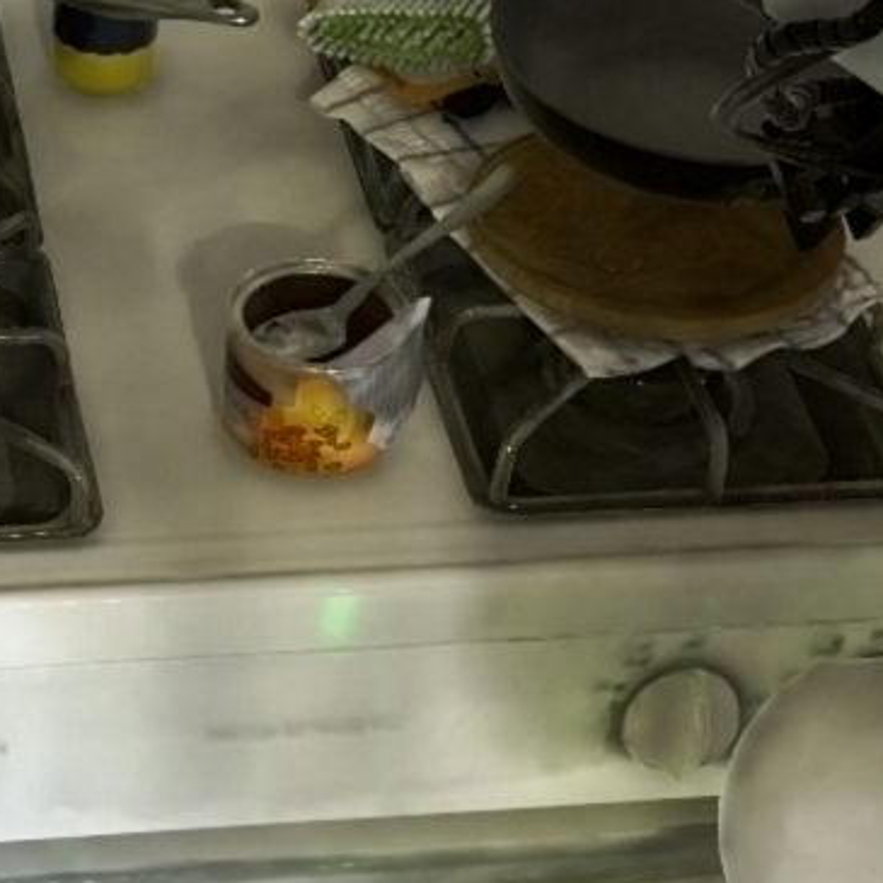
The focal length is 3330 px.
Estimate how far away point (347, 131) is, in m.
1.731
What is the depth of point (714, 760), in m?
1.507
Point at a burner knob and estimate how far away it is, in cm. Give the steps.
Pixel: (659, 707)
Edges: (638, 760), (721, 677)
Apparent size = sqrt((721 - 638)^2 + (760 - 677)^2) = 117 px
Real size ≈ 5.3 cm
Distance = focal length * real size / apparent size = 3330 * 5.3 / 117 = 150.8 cm
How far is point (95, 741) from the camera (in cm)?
146.0
